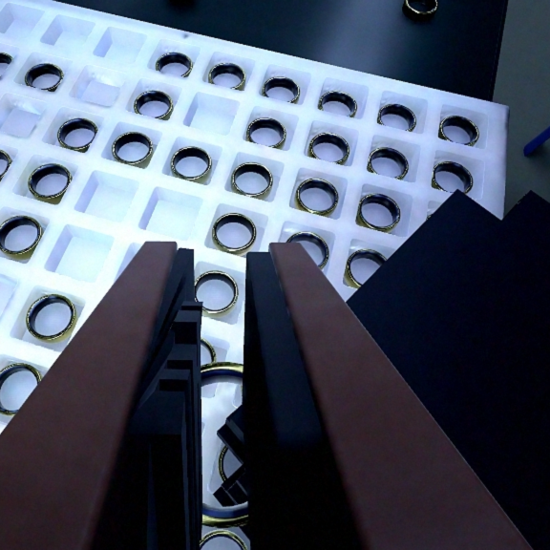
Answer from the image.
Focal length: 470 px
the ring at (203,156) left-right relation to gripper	left
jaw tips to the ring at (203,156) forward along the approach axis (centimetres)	21.7
